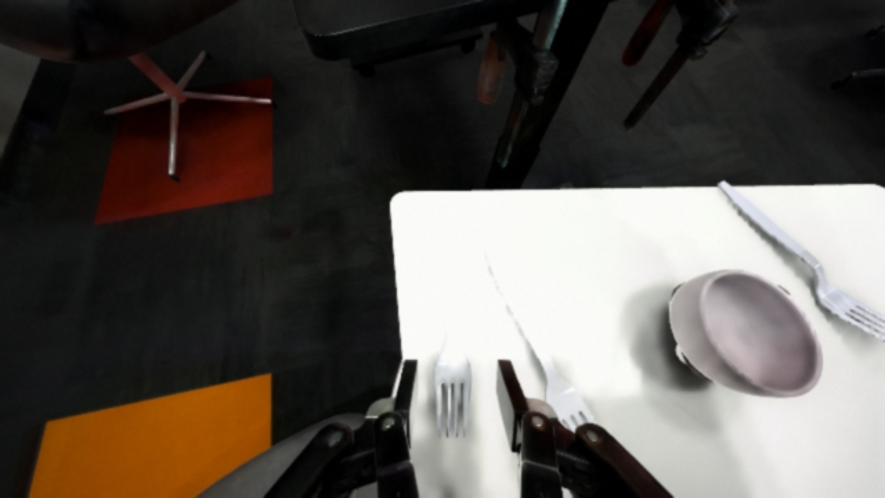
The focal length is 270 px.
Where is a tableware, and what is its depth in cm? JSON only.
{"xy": [768, 324], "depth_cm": 18.4}
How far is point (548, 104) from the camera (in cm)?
46.2
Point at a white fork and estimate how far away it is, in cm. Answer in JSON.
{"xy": [452, 364], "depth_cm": 18.1}
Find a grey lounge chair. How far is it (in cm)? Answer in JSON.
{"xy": [65, 22], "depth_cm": 58.1}
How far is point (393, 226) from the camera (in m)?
0.235
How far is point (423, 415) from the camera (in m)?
0.186
